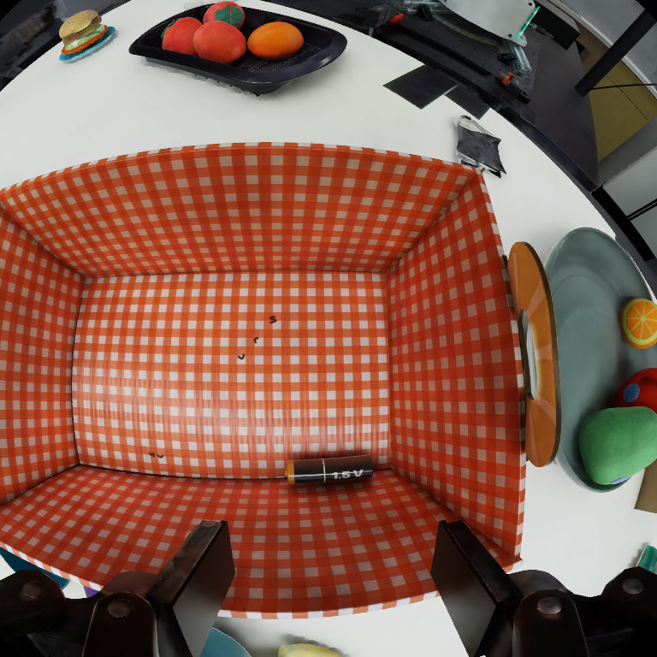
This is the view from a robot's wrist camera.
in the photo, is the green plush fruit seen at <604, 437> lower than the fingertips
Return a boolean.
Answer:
False
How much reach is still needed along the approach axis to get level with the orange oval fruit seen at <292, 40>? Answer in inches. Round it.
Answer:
About 5 inches
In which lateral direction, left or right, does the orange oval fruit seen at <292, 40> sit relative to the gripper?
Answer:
Left
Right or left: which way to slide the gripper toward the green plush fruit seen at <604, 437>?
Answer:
Right
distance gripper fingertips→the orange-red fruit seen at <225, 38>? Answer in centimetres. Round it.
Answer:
About 38 centimetres
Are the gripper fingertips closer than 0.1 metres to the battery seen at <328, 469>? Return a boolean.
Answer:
True
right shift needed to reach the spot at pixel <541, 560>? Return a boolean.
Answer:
True
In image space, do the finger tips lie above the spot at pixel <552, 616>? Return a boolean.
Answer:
True
